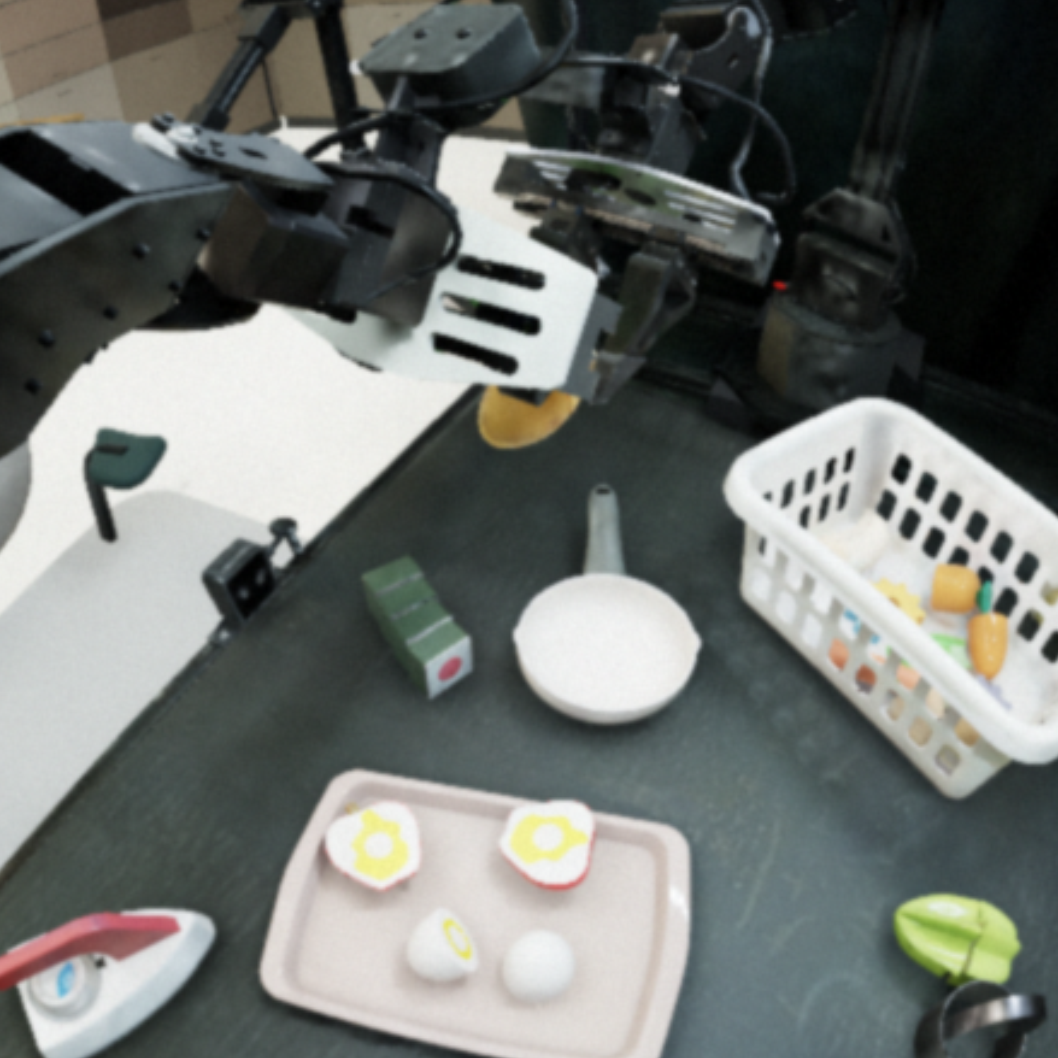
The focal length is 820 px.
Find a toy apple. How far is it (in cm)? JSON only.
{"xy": [379, 832], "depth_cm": 44.7}
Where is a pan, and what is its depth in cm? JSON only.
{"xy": [610, 630], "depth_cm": 55.4}
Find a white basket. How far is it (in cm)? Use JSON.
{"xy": [1032, 690], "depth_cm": 47.4}
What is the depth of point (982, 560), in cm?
49.7
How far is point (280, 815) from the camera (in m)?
0.486
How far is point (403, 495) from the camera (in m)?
0.672
